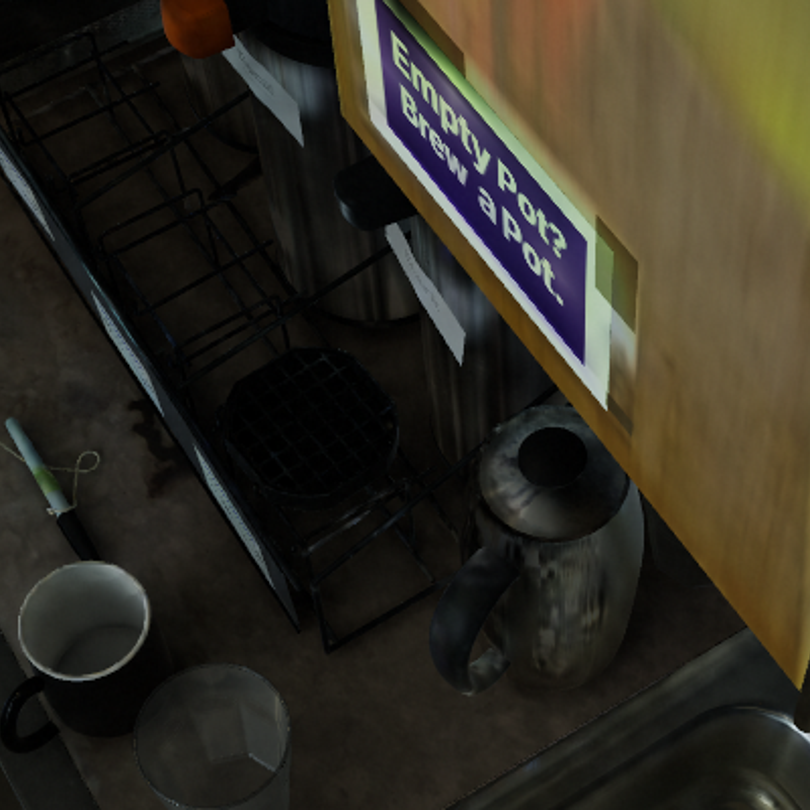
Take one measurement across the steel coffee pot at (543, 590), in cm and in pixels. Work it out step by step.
True size ≈ 11.4 cm
Edges: (457, 533), (637, 580)
Apparent size = sqrt((637 - 457)^2 + (580 - 533)^2) = 186 px
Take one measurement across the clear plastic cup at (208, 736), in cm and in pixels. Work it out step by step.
True size ≈ 9.4 cm
Edges: (133, 736), (291, 736)
Apparent size = 291 - 133 = 158 px
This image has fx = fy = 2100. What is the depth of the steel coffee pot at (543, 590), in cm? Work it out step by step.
Distance = focal length * true size / apparent size = 2100 * 11.4 / 186 = 128.7 cm
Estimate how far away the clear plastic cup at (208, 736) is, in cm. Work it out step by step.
Distance = focal length * true size / apparent size = 2100 * 9.4 / 158 = 124.9 cm
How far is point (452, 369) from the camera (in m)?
1.326
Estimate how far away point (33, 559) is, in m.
1.431
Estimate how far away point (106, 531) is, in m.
1.443
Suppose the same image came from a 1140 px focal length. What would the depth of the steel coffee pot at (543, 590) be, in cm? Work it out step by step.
Distance = focal length * true size / apparent size = 1140 * 11.4 / 186 = 69.9 cm
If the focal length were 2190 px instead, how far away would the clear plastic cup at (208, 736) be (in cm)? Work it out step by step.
Distance = focal length * true size / apparent size = 2190 * 9.4 / 158 = 130.3 cm
